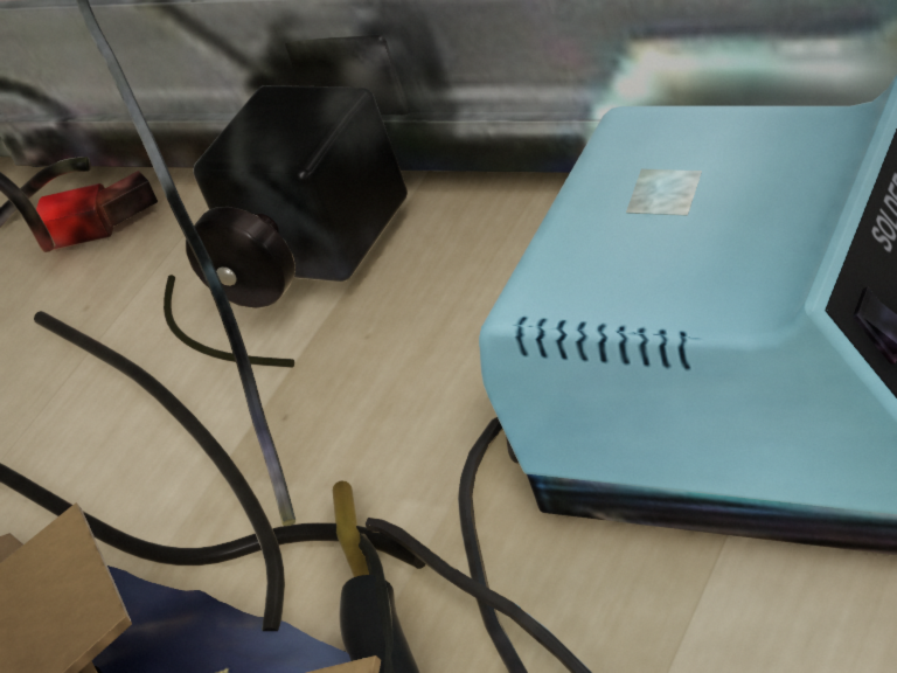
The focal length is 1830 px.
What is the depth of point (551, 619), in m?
0.54
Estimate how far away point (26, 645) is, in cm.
48.0
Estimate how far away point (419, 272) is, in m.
0.69
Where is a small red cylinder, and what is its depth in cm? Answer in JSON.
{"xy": [89, 221], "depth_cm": 75.7}
